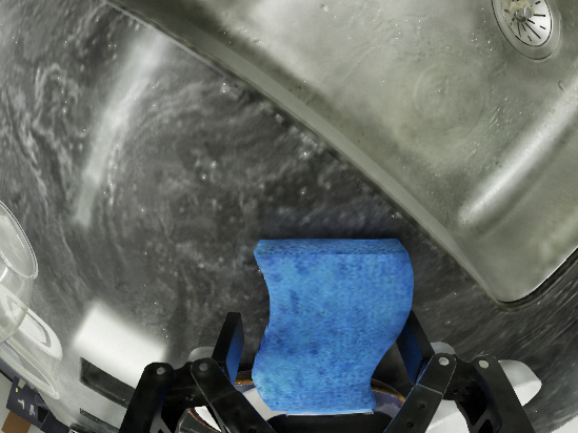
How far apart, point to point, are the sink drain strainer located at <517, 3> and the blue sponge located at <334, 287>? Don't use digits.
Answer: three hundred sixty-nine millimetres
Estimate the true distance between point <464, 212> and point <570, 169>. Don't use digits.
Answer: one hundred thirty-seven millimetres
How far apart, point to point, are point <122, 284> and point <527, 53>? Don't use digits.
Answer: four hundred forty-two millimetres
